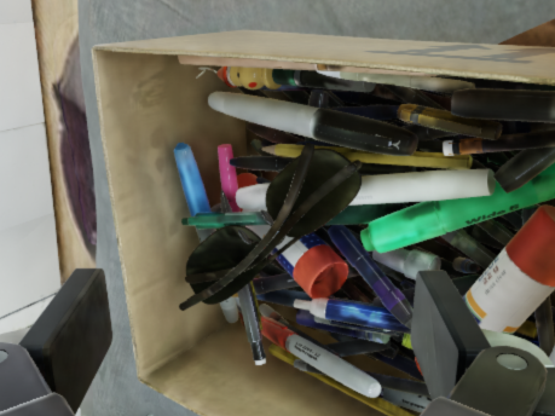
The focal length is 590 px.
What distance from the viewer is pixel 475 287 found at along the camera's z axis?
0.27 m

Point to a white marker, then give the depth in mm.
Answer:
(402,190), 276 mm

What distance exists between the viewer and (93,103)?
4.301 ft

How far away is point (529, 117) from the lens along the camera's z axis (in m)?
0.23

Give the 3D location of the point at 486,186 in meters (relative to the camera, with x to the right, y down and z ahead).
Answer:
(0.090, -0.009, 0.254)

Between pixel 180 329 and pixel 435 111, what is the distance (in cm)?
21.7

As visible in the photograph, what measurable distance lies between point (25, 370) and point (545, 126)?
0.21m

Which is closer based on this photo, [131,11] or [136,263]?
[136,263]

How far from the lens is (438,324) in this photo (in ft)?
0.41

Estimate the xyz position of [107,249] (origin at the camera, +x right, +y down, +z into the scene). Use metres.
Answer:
(-0.418, 0.103, 1.449)

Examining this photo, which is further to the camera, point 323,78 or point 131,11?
point 131,11

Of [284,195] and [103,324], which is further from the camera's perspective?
[284,195]

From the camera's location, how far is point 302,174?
285 millimetres

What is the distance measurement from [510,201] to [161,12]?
95.2cm

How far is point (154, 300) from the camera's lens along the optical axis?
35.6 centimetres

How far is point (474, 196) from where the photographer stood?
0.857 feet

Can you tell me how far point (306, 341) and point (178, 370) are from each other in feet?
0.29

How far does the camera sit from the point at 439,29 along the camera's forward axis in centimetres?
77.2
